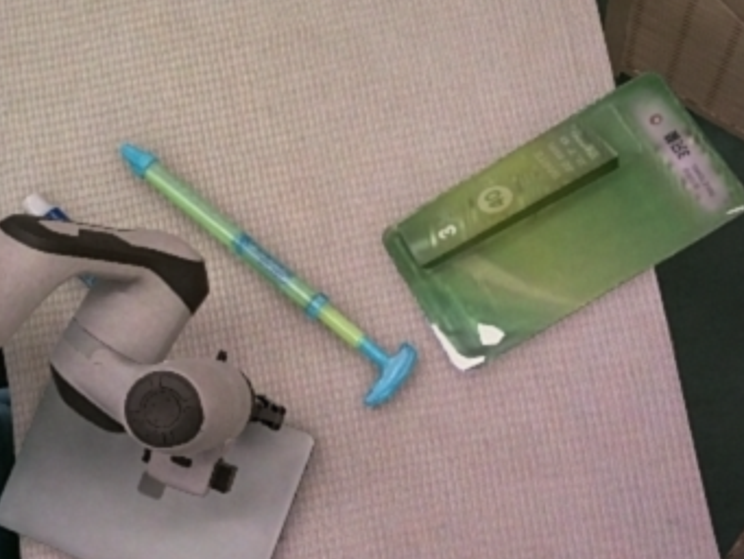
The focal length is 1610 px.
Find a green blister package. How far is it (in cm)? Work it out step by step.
Pixel: (459, 252)
Endpoints: (419, 307), (705, 135)
Apparent size = √((705 - 419)² + (307 - 135)²) = 334 px
Real size ≈ 37.0 cm
Depth = focal length · real size / apparent size = 1610 · 37.0 / 334 = 178.4 cm
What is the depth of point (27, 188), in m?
1.892
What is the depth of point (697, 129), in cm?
179.4
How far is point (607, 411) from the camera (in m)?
1.721
